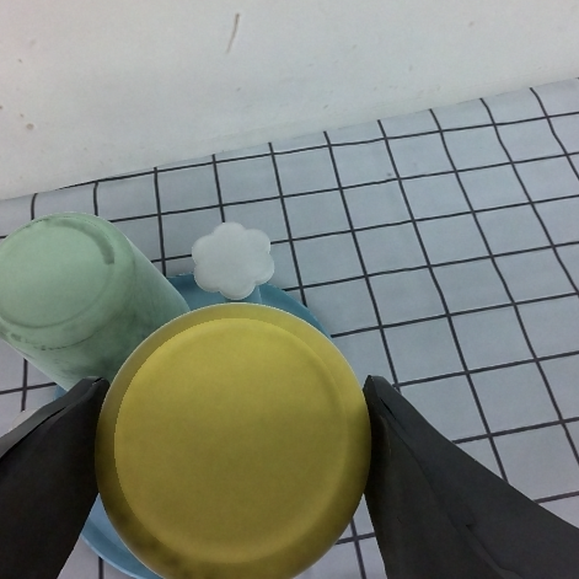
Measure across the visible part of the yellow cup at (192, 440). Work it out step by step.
Actual size ≈ 5.5 cm
Edge pixels: (94, 440), (370, 440)
Size in the image = 370 − 94 = 276 px
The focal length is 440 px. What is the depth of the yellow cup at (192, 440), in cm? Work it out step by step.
Depth = focal length × actual size / size in the image = 440 × 5.5 / 276 = 8.8 cm
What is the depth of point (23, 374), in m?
0.284
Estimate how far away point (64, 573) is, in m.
0.239
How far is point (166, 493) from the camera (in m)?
0.083
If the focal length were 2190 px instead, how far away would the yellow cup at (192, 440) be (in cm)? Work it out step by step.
Depth = focal length × actual size / size in the image = 2190 × 5.5 / 276 = 43.6 cm
